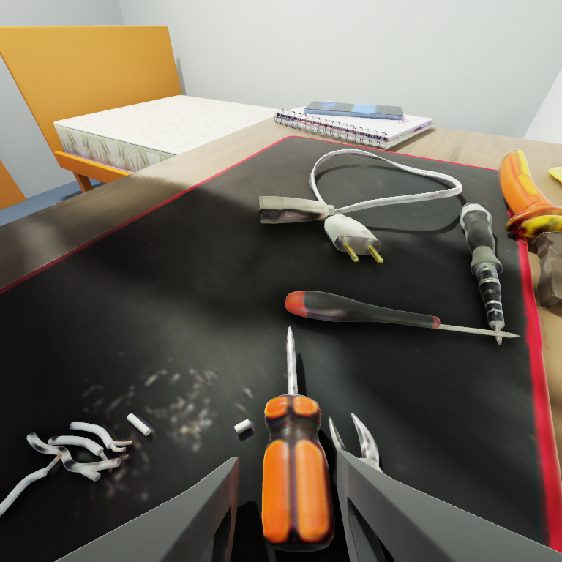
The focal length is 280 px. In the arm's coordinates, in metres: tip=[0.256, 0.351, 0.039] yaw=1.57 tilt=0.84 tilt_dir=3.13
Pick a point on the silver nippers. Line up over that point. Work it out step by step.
Silver nippers: pixel (372, 460)
Where the gripper would land: (287, 479)
Gap right in the picture ≈ 0.033 m
Gap up in the picture ≈ 0.004 m
Picture right, in the arm's axes = (cos(yaw), sin(yaw)) = (cos(1.57), sin(1.57)) = (0.001, 1.000)
Picture up, in the arm's axes = (-sin(yaw), cos(yaw)) = (-1.000, 0.001)
Move = gap right * picture right + gap up * picture up = 0.033 * (0.001, 1.000) + 0.004 * (-1.000, 0.001) = (-0.004, 0.033) m
Target = tip + move = (0.256, 0.351) + (-0.004, 0.033) = (0.252, 0.384) m
Distance to move = sqrt((-0.004)^2 + 0.033^2) = 0.033 m
Lined up before the move (within 0.02 m)? 0.033 >= 0.02, so no
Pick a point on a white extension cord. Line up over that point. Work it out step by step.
White extension cord: pixel (359, 235)
Where the gripper would land: (287, 479)
Gap right in the picture ≈ 0.055 m
Gap up in the picture ≈ 0.139 m
Picture right, in the arm's axes = (cos(yaw), sin(yaw)) = (cos(1.57), sin(1.57)) = (0.001, 1.000)
Picture up, in the arm's axes = (-sin(yaw), cos(yaw)) = (-1.000, 0.001)
Move = gap right * picture right + gap up * picture up = 0.055 * (0.001, 1.000) + 0.139 * (-1.000, 0.001) = (-0.139, 0.055) m
Target = tip + move = (0.256, 0.351) + (-0.139, 0.055) = (0.117, 0.406) m
Distance to move = sqrt((-0.139)^2 + 0.055^2) = 0.149 m
Lined up before the move (within 0.02 m)? 0.149 >= 0.02, so no
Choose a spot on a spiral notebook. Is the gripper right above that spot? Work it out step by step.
Spiral notebook: pixel (385, 136)
Where the gripper would land: (287, 479)
Gap right in the picture ≈ 0.144 m
Gap up in the picture ≈ 0.388 m
Picture right, in the arm's axes = (cos(yaw), sin(yaw)) = (cos(1.57), sin(1.57)) = (0.001, 1.000)
Picture up, in the arm's axes = (-sin(yaw), cos(yaw)) = (-1.000, 0.001)
Move = gap right * picture right + gap up * picture up = 0.144 * (0.001, 1.000) + 0.388 * (-1.000, 0.001) = (-0.388, 0.144) m
Target = tip + move = (0.256, 0.351) + (-0.388, 0.144) = (-0.132, 0.495) m
Distance to move = sqrt((-0.388)^2 + 0.144^2) = 0.414 m
Lined up (within 0.02 m)? 0.414 >= 0.02, so no
